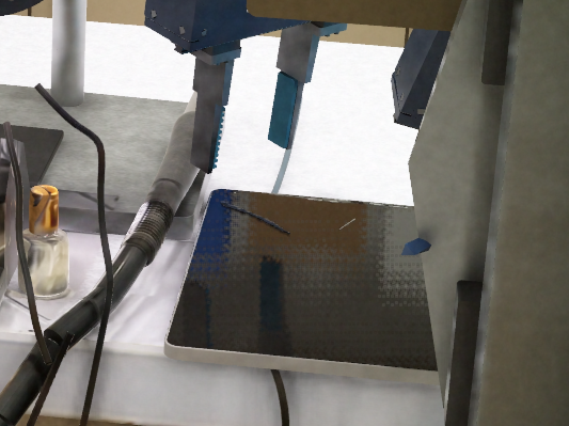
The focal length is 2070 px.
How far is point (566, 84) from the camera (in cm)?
51.9
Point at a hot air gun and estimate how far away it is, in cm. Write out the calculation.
Location: (144, 232)
Edges: (157, 172), (190, 187)
Size in pixels = sqrt((190 - 157)**2 + (187 - 172)**2) = 36 px
Real size ~ 2.3 cm
Distance from the camera = focal length * real size / size in pixels = 2070 * 2.3 / 36 = 132.2 cm
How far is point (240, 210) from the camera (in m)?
1.338
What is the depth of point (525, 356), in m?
0.548
